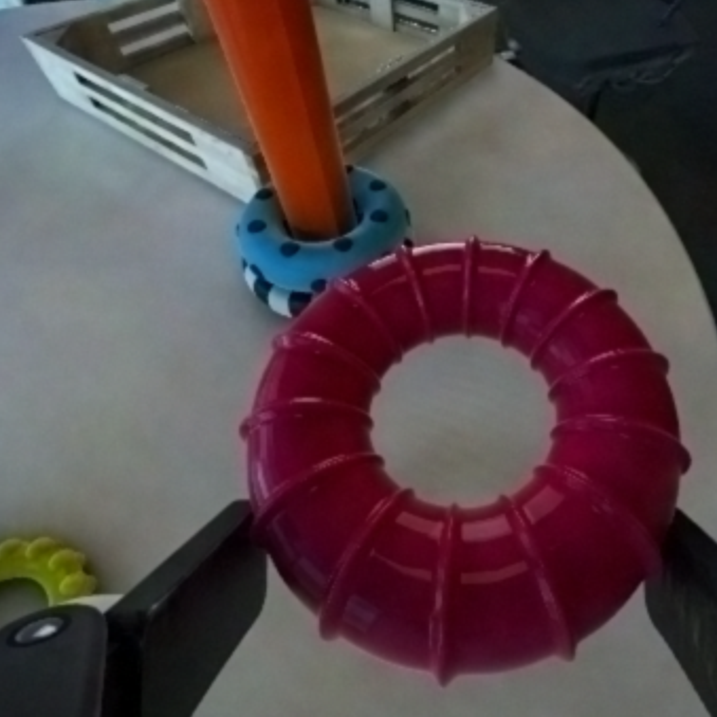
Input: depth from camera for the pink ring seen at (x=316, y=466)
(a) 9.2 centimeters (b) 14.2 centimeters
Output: a
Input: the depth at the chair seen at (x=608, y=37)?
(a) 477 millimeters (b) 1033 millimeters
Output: b
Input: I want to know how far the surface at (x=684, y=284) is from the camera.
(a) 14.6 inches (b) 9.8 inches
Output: b
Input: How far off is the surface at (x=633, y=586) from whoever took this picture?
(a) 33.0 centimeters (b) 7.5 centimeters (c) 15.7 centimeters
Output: b
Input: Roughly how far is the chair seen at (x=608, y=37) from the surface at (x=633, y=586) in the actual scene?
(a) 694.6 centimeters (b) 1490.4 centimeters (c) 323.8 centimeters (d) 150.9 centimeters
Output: d
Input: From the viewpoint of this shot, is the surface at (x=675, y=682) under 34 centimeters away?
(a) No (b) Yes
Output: b
